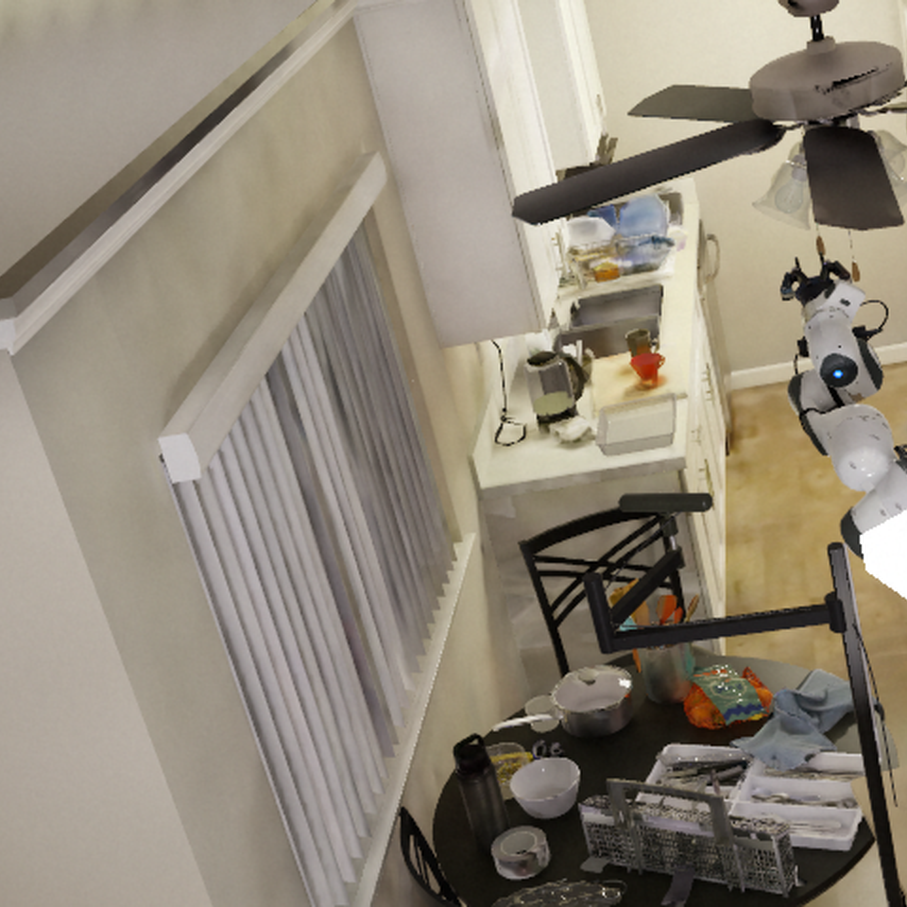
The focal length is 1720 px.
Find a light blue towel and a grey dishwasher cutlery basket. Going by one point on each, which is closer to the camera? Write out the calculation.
Light blue towel: at (788, 745), depth ~ 381.6 cm
Grey dishwasher cutlery basket: at (743, 843), depth ~ 345.3 cm
Compare the depths: 345.3 < 381.6
Closer: grey dishwasher cutlery basket
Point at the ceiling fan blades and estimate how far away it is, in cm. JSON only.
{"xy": [624, 180], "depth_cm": 329.4}
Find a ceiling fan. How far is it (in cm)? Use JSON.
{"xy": [821, 68], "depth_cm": 322.2}
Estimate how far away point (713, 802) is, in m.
3.439
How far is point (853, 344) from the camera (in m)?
3.157
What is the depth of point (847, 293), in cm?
321.1
